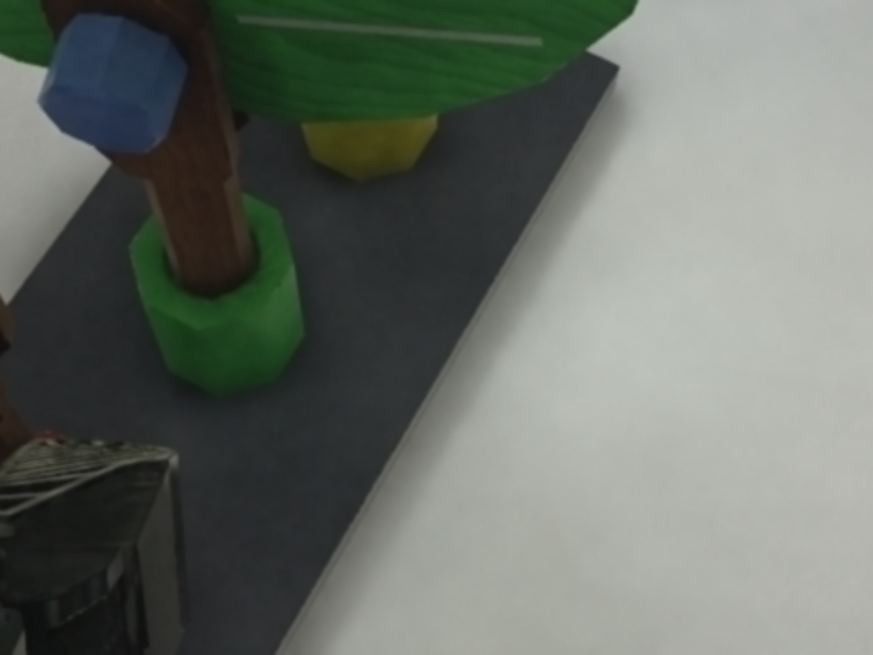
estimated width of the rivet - 0.019 meters.
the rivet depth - 0.216 meters.
